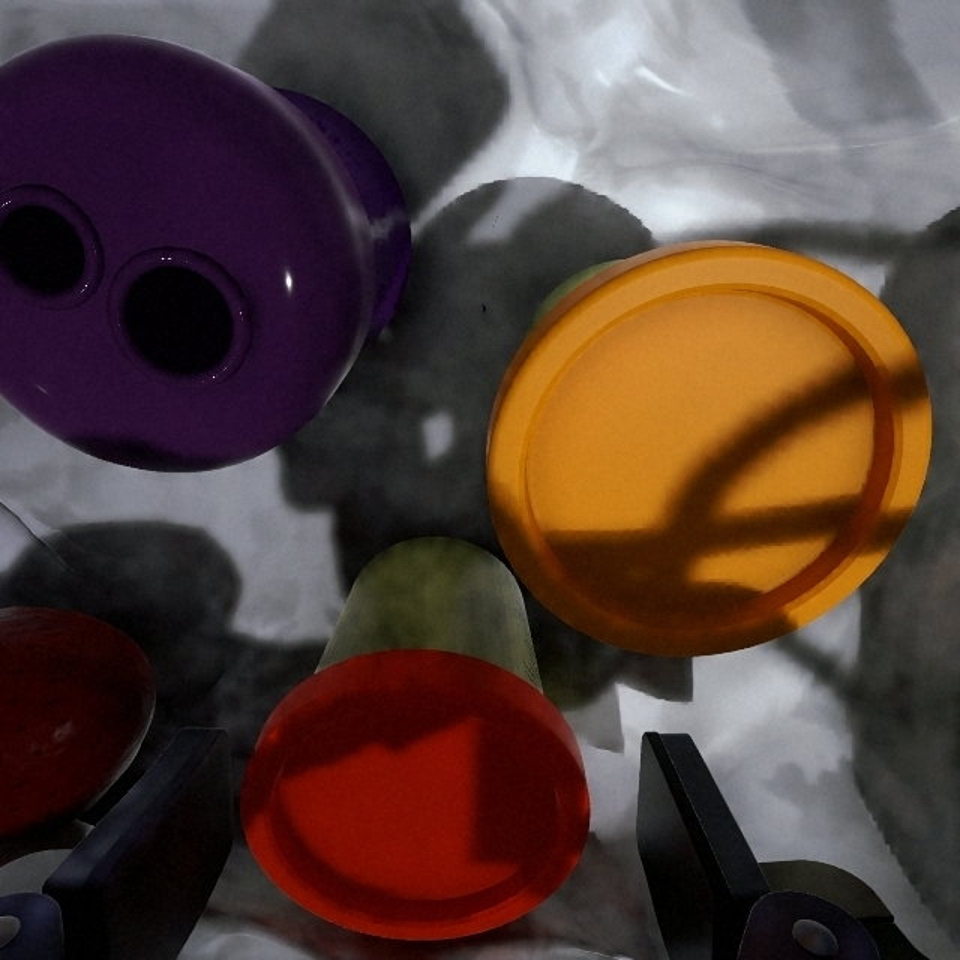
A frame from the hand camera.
* **side shift to align with the point at (663, 111) (inches; positive means left):** -1.4
* **side shift to align with the point at (662, 116) (inches; count left as positive):** -1.4
* **side shift to align with the point at (540, 24) (inches; count left as positive):** -0.6
* **jaw tips to the point at (540, 24) forward along the approach axis (inches):** 0.3
